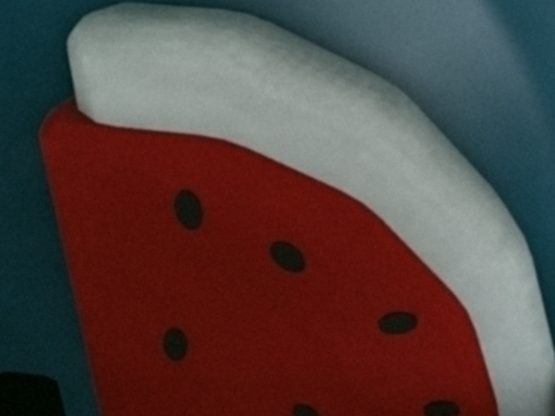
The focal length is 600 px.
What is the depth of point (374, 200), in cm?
8.3
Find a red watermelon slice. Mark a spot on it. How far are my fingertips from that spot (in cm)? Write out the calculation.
Where the fingertips would meet: pixel (306, 364), depth ≈ 11.7 cm
Red watermelon slice: pixel (288, 178), depth ≈ 8.0 cm
Forward = object depth - fingertip depth = 8.0 - 11.7 = -3.7 cm
Right of the fingertips ≈ -0.1 cm
Down from the fingertips ≈ -3.4 cm
Total distance = √(forward² + right² + down²) = √((-3.7)² + (-0.1)² + (-3.4)²) = 5.0 cm
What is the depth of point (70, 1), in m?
0.099
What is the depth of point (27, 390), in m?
0.097
